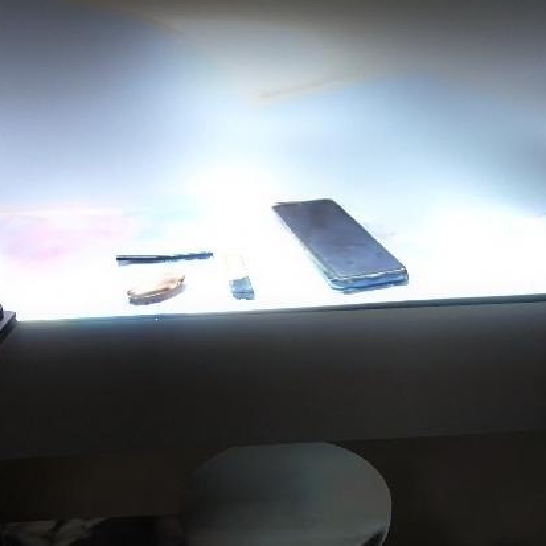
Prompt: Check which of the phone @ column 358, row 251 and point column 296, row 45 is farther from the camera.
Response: Point column 296, row 45 is farther.

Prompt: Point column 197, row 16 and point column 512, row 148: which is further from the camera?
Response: point column 197, row 16

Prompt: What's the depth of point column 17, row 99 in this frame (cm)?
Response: Roughly 133cm.

